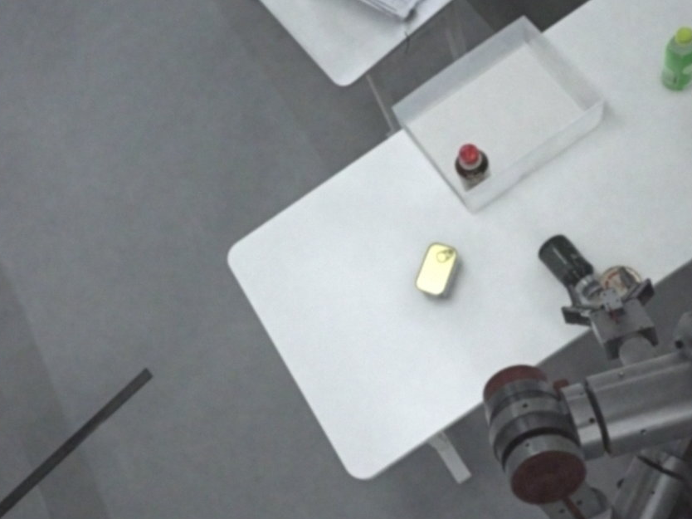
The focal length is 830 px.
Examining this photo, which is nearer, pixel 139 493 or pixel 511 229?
pixel 511 229

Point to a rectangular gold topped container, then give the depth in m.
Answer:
(438, 274), 1.580 m

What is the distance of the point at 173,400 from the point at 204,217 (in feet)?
2.00

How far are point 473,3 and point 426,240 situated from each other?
1389 mm

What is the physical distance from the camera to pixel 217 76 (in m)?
2.94

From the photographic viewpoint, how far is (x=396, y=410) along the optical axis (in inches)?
61.51

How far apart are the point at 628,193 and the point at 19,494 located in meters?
2.04

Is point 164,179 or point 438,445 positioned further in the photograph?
point 164,179

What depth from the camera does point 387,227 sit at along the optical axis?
5.559 feet

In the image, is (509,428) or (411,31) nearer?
(509,428)

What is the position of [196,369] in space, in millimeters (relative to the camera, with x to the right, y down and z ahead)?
(-464, 342, 2583)

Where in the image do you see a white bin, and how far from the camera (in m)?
[538, 100], 1.695 m

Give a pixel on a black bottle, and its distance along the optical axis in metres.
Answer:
(561,264), 1.502 metres

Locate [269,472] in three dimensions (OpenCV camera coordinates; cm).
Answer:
(-22.1, 61.6, 241.0)

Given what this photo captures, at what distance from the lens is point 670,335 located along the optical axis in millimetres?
2231

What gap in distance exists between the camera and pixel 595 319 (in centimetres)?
133.9

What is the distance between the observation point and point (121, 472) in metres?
2.54

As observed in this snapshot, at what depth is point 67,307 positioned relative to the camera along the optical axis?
2.79 metres

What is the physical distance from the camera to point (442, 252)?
159.1cm

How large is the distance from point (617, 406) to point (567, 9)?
1.97m
